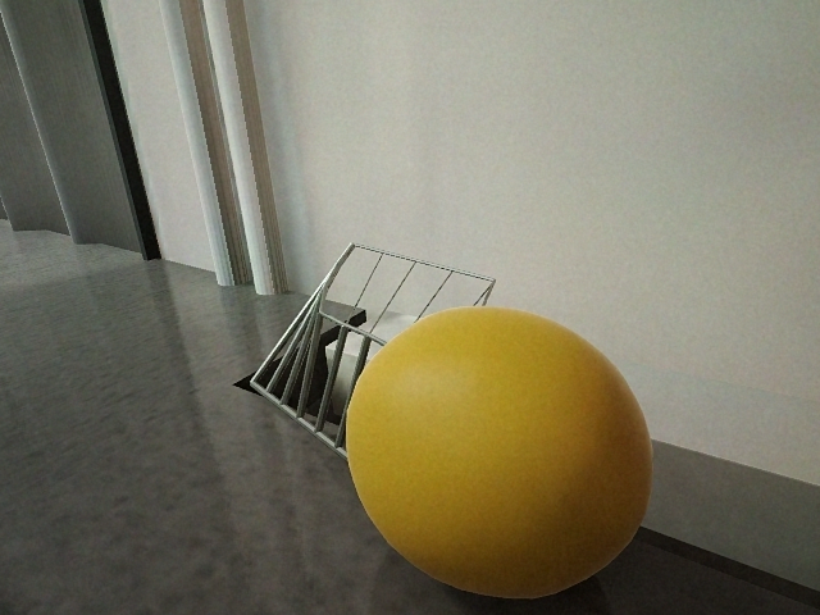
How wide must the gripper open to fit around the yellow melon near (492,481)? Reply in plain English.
The estimated width of the yellow melon near (492,481) is 7.0 centimetres.

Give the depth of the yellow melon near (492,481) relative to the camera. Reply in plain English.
The distance between the lens and the yellow melon near (492,481) is 10.1 centimetres.

